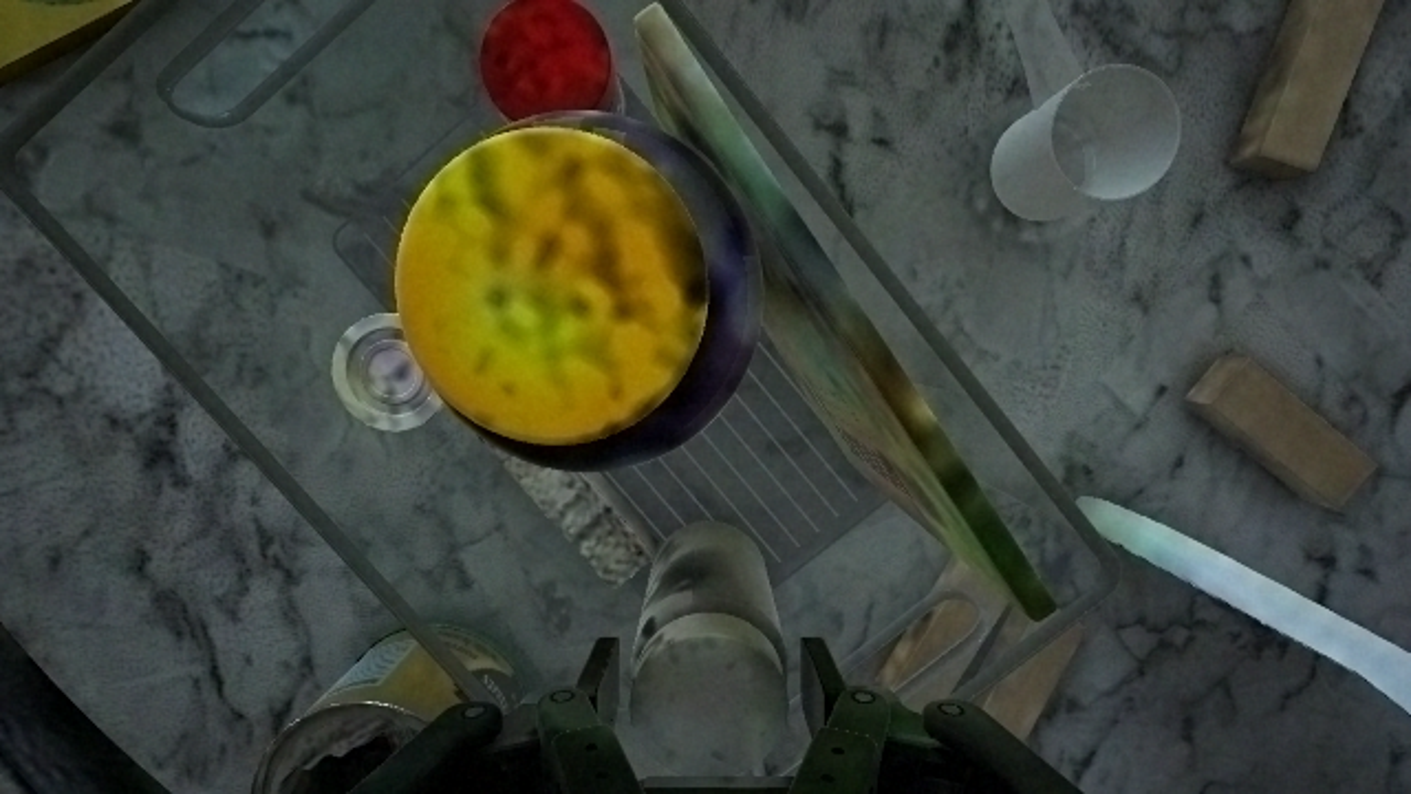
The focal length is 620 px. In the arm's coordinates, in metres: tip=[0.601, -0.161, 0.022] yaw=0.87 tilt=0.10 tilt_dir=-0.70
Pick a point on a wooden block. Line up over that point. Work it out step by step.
Wooden block: pixel (1226, 395)
Going straight down, the gripper lands at: (709, 559)
Offset right in the picture ≈ 0.216 m
Offset up in the picture ≈ 0.076 m
Picture right, in the arm's axes = (cos(yaw), sin(yaw)) = (cos(0.87), sin(0.87)) = (0.645, 0.764)
Picture up, in the arm's axes = (-sin(yaw), cos(yaw)) = (-0.764, 0.645)
Move = offset right * picture right + offset up * picture up = 0.216 * (0.645, 0.764) + 0.076 * (-0.764, 0.645) = (0.081, 0.214) m
Goal = tip + move = (0.601, -0.161) + (0.081, 0.214) = (0.682, 0.053) m
Distance to move = sqrt(0.081^2 + 0.214^2) = 0.229 m
Lined up before the move (within 0.02 m)? 0.229 >= 0.02, so no
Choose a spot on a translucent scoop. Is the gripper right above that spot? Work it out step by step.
Translucent scoop: pixel (1088, 146)
Going straight down, the gripper lands at: (709, 559)
Offset right in the picture ≈ 0.159 m
Offset up in the picture ≈ 0.180 m
Picture right, in the arm's axes = (cos(yaw), sin(yaw)) = (cos(0.87), sin(0.87)) = (0.645, 0.764)
Picture up, in the arm's axes = (-sin(yaw), cos(yaw)) = (-0.764, 0.645)
Move = offset right * picture right + offset up * picture up = 0.159 * (0.645, 0.764) + 0.180 * (-0.764, 0.645) = (-0.035, 0.238) m
Goal = tip + move = (0.601, -0.161) + (-0.035, 0.238) = (0.566, 0.077) m
Distance to move = sqrt((-0.035)^2 + 0.238^2) = 0.241 m
Lined up (within 0.02 m)? 0.241 >= 0.02, so no
